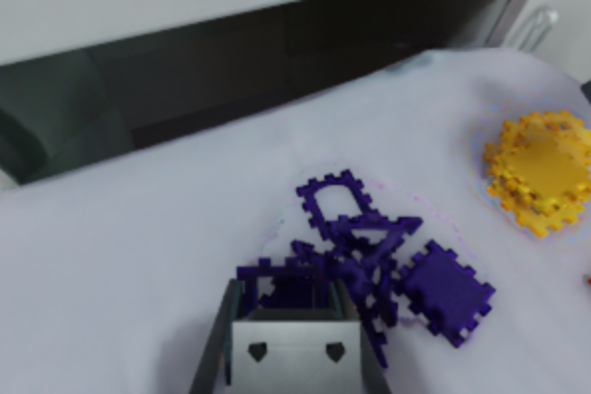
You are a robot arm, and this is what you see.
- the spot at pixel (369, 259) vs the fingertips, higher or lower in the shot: Higher.
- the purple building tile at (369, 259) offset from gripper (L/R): Right 55 millimetres.
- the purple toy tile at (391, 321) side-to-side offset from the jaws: Right 62 millimetres.
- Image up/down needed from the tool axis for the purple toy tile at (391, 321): Down.
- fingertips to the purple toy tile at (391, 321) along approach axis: 15 millimetres.
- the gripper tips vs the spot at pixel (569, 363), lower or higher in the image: Higher.
